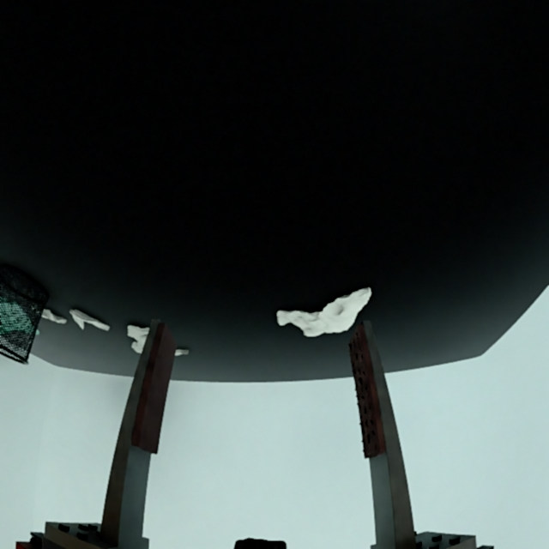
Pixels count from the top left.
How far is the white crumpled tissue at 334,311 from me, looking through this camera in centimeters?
Approx. 24.0 centimeters.
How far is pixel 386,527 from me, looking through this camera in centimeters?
Approx. 6.1 centimeters.
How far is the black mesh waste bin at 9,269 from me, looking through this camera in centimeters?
Approx. 21.7 centimeters.
